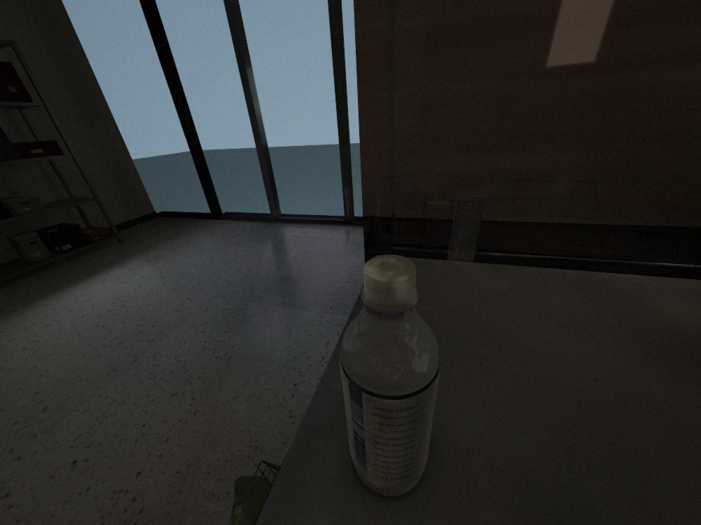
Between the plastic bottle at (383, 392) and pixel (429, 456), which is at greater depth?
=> pixel (429, 456)
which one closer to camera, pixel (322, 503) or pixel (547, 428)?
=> pixel (322, 503)
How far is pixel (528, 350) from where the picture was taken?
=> 0.324 metres
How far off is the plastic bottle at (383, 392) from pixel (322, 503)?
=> 0.145 metres
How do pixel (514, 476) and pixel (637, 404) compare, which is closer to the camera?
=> pixel (514, 476)
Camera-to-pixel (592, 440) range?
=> 0.232 metres
